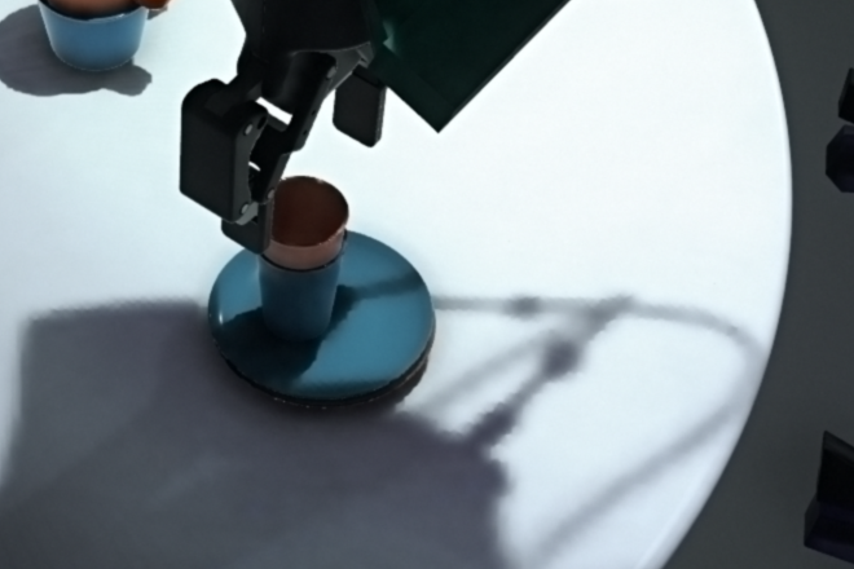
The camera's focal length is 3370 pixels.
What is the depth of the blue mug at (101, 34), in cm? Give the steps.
True span ≈ 5.0 cm
Edge pixels: (41, 15), (139, 46)
Span in the image = √((139 − 41)² + (46 − 15)²) = 103 px
Depth = focal length × true span ÷ span in the image = 3370 × 5.0 ÷ 103 = 163.6 cm
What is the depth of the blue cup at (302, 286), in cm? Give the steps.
True span ≈ 3.4 cm
Edge pixels: (260, 292), (337, 283)
Span in the image = √((337 − 260)² + (292 − 283)²) = 78 px
Depth = focal length × true span ÷ span in the image = 3370 × 3.4 ÷ 78 = 146.9 cm
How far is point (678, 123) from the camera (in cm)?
157.6
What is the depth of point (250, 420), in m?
1.454
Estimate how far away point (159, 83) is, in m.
1.582
